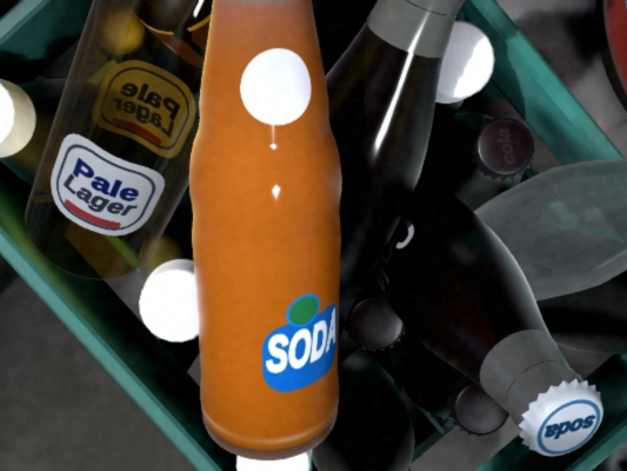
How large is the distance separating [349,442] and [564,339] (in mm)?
121

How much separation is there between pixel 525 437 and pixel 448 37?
0.458ft

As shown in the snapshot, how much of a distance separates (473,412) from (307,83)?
0.194 m

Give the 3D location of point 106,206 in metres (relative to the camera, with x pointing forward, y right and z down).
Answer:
(0.304, -0.082, -0.011)

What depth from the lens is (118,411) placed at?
59.4cm

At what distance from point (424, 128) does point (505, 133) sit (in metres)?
0.077

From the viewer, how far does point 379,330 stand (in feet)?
1.150

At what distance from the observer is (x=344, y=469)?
38.3 centimetres

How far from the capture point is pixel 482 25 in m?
0.329

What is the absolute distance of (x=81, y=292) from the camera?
0.350m

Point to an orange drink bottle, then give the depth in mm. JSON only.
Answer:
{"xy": [265, 48], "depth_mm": 223}

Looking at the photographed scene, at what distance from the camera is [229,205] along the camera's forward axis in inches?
9.47

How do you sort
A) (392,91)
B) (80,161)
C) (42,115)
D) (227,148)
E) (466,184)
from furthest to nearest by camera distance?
1. (466,184)
2. (42,115)
3. (80,161)
4. (392,91)
5. (227,148)

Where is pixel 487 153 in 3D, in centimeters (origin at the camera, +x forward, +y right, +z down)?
(34.4, 7.9, -3.7)

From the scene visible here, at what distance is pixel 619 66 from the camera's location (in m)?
0.498

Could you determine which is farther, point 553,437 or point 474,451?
point 474,451

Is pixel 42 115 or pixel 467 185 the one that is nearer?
pixel 42 115

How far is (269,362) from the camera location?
10.59 inches
